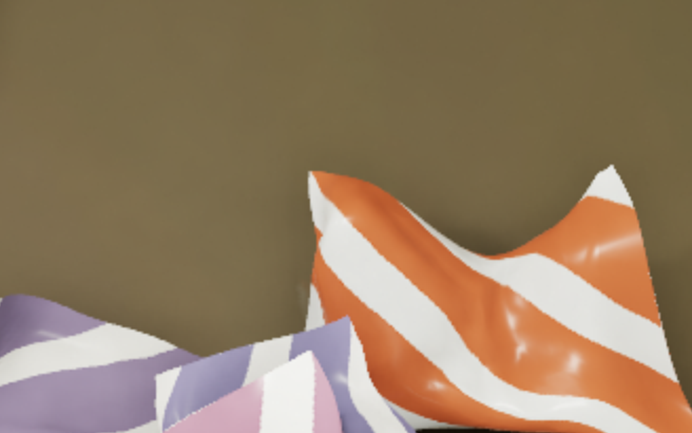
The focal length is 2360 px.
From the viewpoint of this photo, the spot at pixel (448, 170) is five hundred sixty-eight millimetres away.
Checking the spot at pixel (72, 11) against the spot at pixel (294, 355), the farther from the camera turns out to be the spot at pixel (72, 11).
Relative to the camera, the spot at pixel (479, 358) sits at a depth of five hundred twenty-five millimetres.
